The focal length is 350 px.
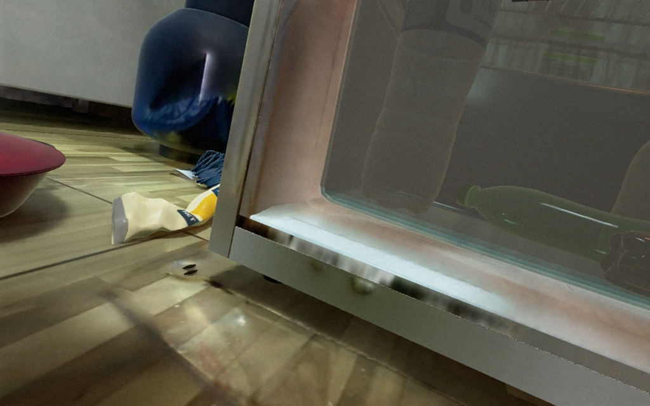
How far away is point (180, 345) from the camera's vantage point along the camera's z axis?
9.96 inches

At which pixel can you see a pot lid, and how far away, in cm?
[19,155], 35.7 cm

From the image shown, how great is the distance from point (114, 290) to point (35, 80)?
87.0 centimetres

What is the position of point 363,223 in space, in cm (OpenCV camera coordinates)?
(4.5, 2.4, 40.5)

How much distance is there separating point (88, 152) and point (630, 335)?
3.070 ft

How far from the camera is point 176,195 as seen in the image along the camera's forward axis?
24.22 inches

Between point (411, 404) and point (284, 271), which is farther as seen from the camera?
point (284, 271)

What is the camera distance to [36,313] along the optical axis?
0.815 feet

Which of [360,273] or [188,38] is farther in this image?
[188,38]

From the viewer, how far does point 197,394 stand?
0.214 m

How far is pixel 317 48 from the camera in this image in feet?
1.095

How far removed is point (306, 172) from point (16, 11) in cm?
88.7

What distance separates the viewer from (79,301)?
0.892ft

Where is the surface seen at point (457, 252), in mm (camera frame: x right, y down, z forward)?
(148, 55, 385)

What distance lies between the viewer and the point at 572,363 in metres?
0.231

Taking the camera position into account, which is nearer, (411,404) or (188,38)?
(411,404)

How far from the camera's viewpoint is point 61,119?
1114mm

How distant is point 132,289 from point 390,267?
22.7cm
